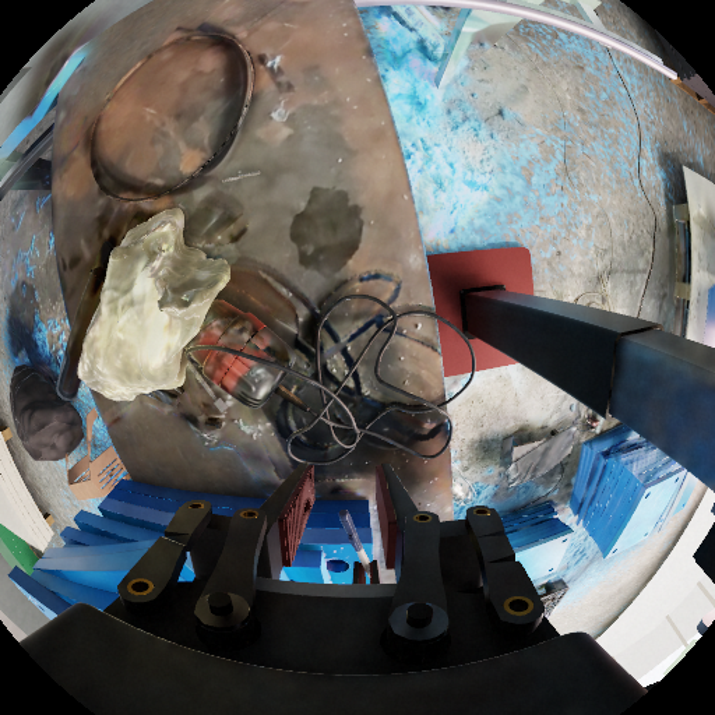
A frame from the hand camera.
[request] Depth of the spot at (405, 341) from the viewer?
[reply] 388 mm or so.
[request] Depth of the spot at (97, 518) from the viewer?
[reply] 365 mm or so.
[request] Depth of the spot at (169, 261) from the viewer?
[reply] 288 mm or so.
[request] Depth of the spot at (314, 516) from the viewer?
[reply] 423 mm or so.
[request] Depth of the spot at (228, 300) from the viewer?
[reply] 370 mm or so.
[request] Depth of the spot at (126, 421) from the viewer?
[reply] 422 mm or so.
